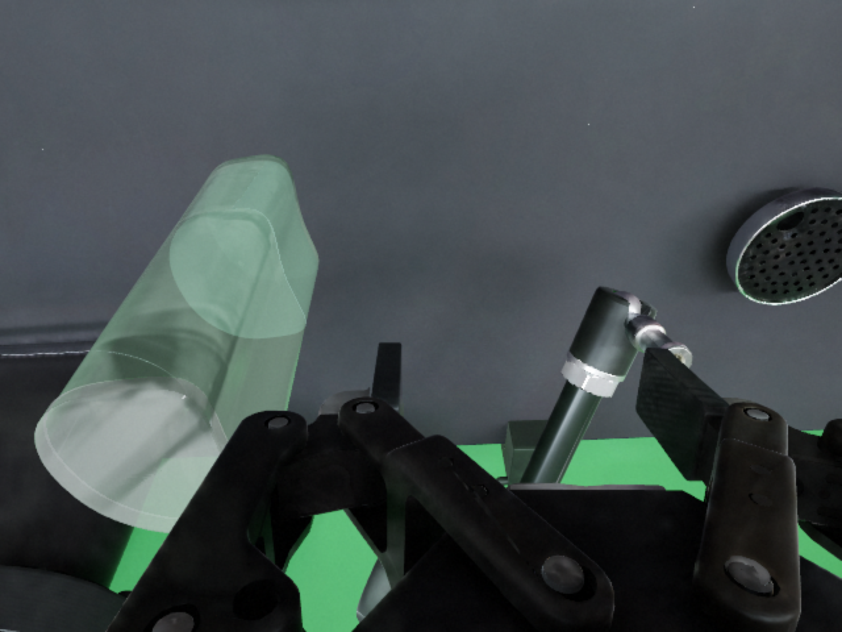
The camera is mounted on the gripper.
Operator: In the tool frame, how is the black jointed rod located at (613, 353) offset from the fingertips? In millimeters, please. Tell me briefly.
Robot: Go 66 mm right, 35 mm down and 83 mm forward.
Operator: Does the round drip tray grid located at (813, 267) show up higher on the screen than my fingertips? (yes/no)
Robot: Yes.
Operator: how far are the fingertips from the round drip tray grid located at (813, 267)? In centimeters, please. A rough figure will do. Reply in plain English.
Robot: Straight-line range from the fingertips to the round drip tray grid located at (813, 267): 33 cm.
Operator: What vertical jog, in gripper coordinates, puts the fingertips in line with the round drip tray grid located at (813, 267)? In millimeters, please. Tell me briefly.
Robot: Shift 26 mm down.
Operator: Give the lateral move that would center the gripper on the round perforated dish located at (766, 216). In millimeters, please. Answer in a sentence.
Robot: Compared with the fingertips, the round perforated dish located at (766, 216) sits off to the side by 204 mm right.
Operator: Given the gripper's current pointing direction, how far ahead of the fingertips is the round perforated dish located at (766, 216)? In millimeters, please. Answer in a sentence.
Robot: Along the gripper's pointing direction, the round perforated dish located at (766, 216) lies ahead of the fingertips by 200 mm.
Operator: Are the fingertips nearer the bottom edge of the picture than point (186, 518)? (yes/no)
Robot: No.
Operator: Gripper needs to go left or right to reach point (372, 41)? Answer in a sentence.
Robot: In the photo, point (372, 41) is found to the left of the gripper.
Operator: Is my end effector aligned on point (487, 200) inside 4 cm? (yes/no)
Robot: Yes
